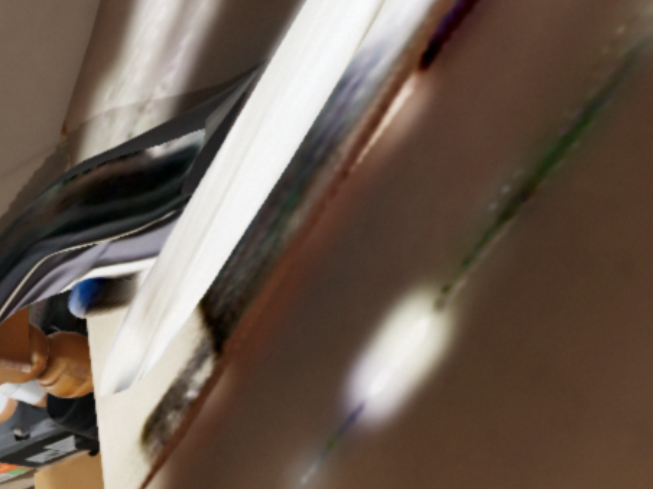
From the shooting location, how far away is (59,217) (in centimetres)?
101.0

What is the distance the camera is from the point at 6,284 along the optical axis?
3.395ft

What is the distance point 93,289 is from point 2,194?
0.121m

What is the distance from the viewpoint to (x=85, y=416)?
4.778ft

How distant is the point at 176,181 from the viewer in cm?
102.2

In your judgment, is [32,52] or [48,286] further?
[32,52]

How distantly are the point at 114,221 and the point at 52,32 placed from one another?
224mm

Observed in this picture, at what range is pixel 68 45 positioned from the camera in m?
1.173

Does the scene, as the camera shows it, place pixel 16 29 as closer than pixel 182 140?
No

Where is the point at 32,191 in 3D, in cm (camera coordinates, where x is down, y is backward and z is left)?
(-4.6, -114.9, 25.6)

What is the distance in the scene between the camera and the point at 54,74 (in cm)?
116.6

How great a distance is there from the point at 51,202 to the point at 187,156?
0.108 m

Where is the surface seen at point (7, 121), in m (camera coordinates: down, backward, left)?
(-0.105, -1.136, 0.274)

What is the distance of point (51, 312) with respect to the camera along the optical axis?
149.3 cm

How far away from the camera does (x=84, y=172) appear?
0.995 metres

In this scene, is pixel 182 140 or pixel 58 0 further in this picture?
pixel 58 0

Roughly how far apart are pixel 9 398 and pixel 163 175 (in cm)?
70.0

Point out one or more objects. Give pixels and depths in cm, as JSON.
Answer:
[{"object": "black shoe box", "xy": [36, 455], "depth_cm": 168.0}]
